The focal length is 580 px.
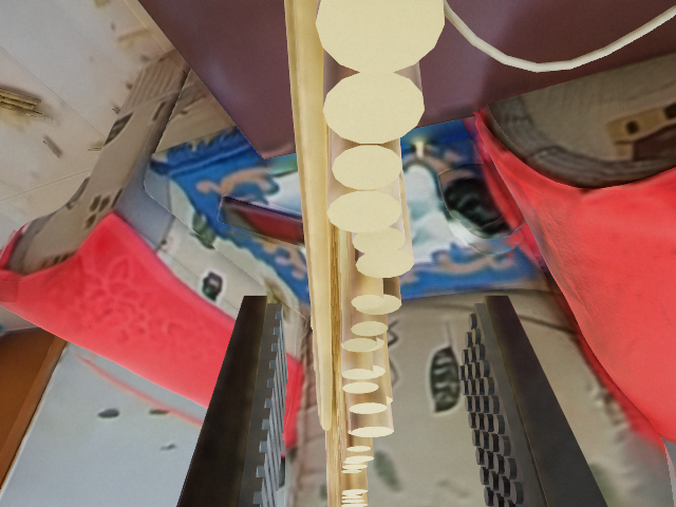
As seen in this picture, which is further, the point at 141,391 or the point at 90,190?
the point at 141,391

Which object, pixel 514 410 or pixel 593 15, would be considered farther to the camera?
pixel 593 15

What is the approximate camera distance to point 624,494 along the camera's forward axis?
904mm

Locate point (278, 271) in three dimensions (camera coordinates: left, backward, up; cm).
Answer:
(11.0, -106.3, -3.4)

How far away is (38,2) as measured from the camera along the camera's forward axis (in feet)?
3.765

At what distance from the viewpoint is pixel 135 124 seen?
1038 mm

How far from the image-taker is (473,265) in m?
0.932

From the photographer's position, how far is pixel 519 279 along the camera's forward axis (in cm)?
94.4

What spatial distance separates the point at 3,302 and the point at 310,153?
3.177 ft

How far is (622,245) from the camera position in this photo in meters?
0.521

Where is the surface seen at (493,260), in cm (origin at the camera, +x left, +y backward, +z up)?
(-24.4, -90.8, -1.1)

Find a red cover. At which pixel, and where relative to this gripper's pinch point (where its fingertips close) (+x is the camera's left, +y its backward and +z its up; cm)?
(137, 288), offset (33.7, -83.2, -3.9)

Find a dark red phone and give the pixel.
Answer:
[267,221]

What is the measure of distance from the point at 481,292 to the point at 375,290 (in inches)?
36.76

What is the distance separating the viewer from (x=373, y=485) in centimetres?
112.3

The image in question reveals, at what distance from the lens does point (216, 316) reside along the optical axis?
1.071 m

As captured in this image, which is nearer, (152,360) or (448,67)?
(448,67)

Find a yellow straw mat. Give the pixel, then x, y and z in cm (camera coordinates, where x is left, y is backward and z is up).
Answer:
(360,43), at (-0.2, -5.0, 1.8)

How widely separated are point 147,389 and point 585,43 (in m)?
1.780

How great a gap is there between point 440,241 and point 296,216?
0.738ft
